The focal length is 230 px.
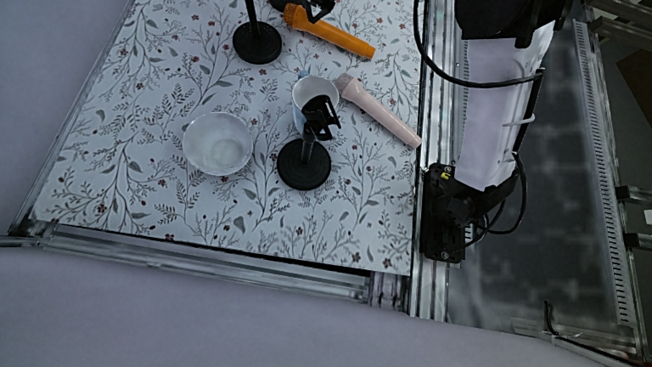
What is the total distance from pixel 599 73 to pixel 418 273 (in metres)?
0.800

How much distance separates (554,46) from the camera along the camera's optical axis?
0.665 meters

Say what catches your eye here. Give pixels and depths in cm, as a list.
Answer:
- tall black microphone stand (255, 42): 51.9 cm
- orange microphone (338, 37): 54.3 cm
- light pink microphone (351, 91): 49.9 cm
- white bowl (216, 155): 46.2 cm

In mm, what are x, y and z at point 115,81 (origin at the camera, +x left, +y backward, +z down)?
(441, -480, -214)

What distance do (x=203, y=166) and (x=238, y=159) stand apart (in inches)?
2.63

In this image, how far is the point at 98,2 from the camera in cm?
48.0

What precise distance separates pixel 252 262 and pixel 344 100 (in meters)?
0.409

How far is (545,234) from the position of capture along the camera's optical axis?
1.690 feet

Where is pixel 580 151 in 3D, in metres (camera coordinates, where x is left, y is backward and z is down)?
(-0.649, -0.584, -0.081)

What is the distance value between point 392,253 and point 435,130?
310 mm

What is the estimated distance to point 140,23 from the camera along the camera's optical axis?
0.521 metres

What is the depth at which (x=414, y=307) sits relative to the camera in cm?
44.3

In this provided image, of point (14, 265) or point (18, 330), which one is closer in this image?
point (18, 330)

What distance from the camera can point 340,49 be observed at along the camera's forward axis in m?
0.572

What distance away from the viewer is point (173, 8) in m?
0.541

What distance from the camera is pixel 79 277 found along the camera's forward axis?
30.6 centimetres

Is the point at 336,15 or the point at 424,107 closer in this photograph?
the point at 424,107

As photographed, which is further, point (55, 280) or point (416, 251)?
point (416, 251)
